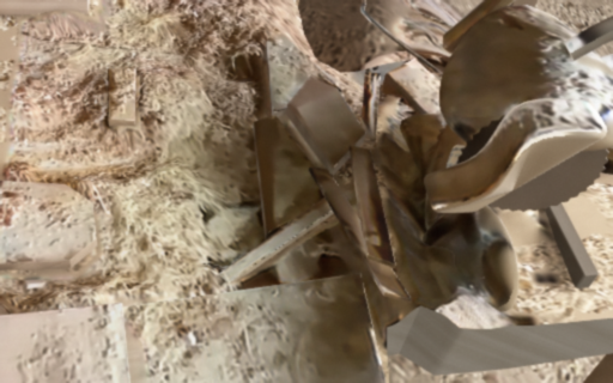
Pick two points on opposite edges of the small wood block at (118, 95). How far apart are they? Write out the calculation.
Physical size ≈ 3.9 cm
Opposite edges: (107, 95), (135, 95)
Size in the image = 135 - 107 = 28 px
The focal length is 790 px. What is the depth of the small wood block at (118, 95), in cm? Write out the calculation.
Distance = focal length · physical size / size in the image = 790 · 3.9 / 28 = 110.0 cm
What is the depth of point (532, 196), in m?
1.030
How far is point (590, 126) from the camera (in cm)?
81.6
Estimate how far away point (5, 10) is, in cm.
124.3
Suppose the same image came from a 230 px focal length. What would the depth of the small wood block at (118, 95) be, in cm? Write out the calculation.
Distance = focal length · physical size / size in the image = 230 · 3.9 / 28 = 32.0 cm
